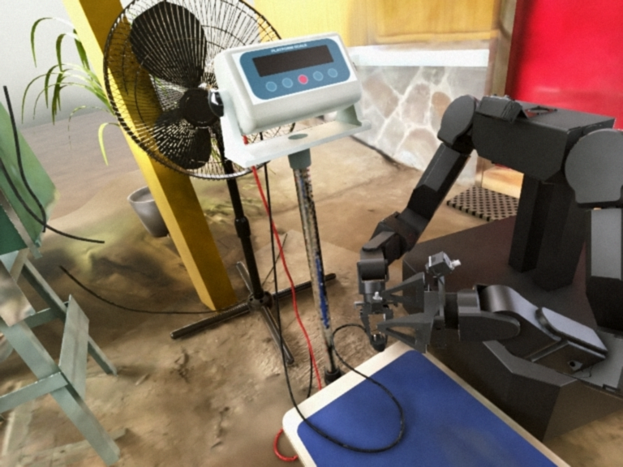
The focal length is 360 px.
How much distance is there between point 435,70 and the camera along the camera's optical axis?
2.04 m

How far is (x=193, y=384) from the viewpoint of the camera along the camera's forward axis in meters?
1.16

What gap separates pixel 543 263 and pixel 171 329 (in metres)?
1.29

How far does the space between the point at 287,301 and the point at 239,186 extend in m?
1.26

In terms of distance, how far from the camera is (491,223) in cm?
129.5

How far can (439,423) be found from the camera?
2.581 feet

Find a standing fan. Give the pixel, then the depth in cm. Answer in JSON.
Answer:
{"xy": [169, 31], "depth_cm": 87.2}

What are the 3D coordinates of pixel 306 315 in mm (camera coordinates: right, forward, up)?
(-20, 1373, -317)

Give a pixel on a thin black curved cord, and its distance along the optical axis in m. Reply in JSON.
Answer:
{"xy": [16, 135], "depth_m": 0.726}

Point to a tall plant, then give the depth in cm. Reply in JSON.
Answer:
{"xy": [82, 69], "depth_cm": 176.2}

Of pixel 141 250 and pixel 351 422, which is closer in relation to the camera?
pixel 351 422

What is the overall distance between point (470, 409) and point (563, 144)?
23.26 inches

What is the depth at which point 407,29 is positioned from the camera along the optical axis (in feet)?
6.88

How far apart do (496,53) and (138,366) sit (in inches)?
81.23

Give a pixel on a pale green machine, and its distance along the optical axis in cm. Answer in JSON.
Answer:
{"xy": [14, 246], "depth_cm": 71.4}

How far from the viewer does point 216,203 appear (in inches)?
91.65

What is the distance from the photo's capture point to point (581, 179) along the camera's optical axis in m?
0.64

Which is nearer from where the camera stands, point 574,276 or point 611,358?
point 611,358

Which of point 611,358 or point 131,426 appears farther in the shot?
point 131,426

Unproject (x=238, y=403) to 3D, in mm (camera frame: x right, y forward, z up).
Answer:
(-220, 1083, -516)

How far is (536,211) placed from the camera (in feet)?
3.10

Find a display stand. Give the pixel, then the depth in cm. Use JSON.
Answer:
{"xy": [298, 83], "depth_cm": 61.2}
